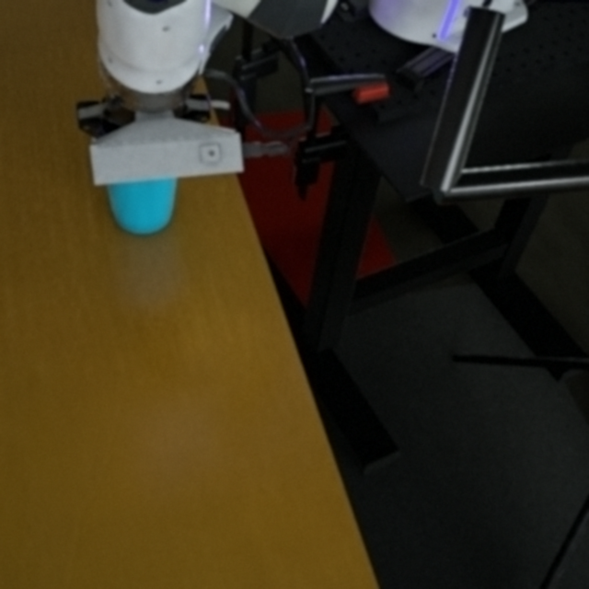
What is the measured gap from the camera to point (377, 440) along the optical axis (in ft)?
5.397

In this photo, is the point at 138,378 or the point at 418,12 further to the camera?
the point at 418,12

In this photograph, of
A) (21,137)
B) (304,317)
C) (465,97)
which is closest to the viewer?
(465,97)

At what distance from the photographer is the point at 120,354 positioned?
88.7cm

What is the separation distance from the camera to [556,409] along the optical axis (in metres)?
1.780

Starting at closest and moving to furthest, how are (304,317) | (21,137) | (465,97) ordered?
(465,97), (21,137), (304,317)

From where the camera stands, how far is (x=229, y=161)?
2.555ft

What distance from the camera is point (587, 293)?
1.988 meters

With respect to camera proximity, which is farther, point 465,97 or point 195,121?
point 195,121

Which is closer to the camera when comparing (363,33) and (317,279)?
(363,33)

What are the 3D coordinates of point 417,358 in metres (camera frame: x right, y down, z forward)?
(0.260, 0.135, 1.823)

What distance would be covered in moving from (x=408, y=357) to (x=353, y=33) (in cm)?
83.0

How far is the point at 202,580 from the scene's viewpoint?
753 mm

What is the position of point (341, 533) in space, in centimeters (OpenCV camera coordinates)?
(4.4, 22.0, 79.3)

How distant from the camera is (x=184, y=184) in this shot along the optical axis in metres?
1.048

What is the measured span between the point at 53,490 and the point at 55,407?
3.49 inches

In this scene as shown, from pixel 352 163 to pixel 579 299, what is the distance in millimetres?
863

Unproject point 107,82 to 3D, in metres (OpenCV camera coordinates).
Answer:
(-0.163, -0.184, 0.749)

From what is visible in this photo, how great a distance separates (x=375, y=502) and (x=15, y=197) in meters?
0.918

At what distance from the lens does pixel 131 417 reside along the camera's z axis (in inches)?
33.23

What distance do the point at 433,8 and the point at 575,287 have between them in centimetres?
106.3

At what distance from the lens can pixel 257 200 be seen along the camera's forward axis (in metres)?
2.060

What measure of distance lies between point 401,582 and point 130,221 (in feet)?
2.911
